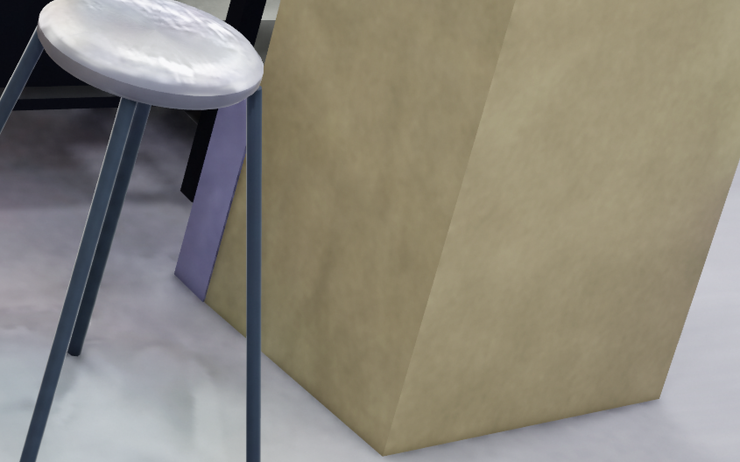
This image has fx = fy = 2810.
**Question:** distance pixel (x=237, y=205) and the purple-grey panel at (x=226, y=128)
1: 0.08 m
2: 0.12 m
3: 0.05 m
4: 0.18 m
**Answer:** 2

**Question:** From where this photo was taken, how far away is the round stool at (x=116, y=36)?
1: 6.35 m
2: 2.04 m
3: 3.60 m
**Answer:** 3

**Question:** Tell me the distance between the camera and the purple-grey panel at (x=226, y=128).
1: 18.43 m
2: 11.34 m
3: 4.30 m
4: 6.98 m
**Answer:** 3

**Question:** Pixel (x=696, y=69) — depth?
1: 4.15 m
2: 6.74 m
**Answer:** 1

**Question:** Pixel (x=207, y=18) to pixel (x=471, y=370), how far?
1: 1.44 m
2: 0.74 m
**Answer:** 2

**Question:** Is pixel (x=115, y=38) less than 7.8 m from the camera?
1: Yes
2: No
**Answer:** 1

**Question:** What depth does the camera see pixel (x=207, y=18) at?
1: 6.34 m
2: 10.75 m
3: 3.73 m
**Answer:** 3

